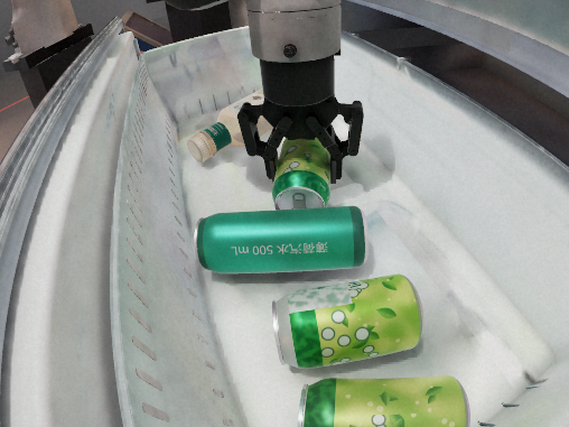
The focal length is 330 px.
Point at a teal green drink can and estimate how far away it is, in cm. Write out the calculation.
Pixel: (241, 250)
Edge pixels: (194, 245), (368, 236)
Size in the image = sqrt((368 - 194)^2 + (245 - 236)^2) = 174 px
Physical size: about 16.4 cm
Distance = focal length * physical size / size in the image = 330 * 16.4 / 174 = 31.1 cm
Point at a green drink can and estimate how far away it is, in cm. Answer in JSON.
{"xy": [385, 324], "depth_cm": 22.3}
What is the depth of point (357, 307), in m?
0.229
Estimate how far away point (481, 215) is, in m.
0.313
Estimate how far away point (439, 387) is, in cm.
18.3
